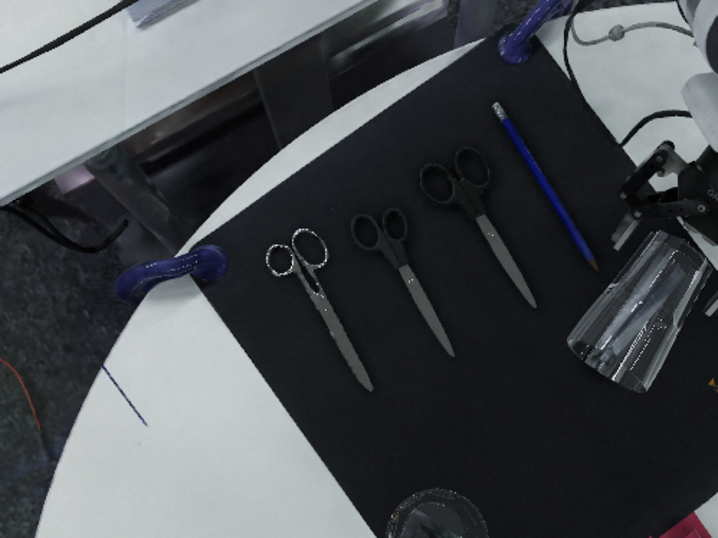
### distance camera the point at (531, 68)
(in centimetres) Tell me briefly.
Close to 116.7 cm.

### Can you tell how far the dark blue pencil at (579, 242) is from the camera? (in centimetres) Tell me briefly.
Somewhere near 113.6 cm.

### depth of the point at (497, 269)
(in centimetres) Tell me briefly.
I'd estimate 114.3 cm.

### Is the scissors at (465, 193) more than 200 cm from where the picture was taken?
No

